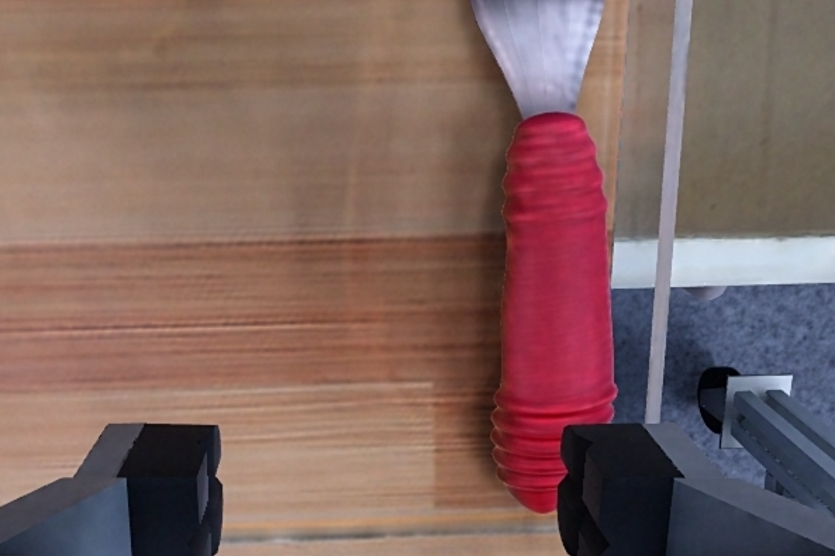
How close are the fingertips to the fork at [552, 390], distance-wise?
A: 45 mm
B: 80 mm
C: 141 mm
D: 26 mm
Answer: A
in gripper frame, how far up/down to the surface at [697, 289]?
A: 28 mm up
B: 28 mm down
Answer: B
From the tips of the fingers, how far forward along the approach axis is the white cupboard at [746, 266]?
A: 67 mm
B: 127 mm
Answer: B
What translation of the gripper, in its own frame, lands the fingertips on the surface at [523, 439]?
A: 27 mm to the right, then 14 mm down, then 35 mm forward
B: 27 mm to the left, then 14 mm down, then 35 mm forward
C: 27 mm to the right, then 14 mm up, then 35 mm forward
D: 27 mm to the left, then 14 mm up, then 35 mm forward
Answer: A
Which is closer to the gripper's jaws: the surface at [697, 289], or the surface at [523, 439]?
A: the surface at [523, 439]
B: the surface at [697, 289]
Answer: A
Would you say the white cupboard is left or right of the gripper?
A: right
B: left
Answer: A
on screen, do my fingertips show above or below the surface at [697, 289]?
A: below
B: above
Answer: A
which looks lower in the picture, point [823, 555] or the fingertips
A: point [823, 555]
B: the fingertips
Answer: A
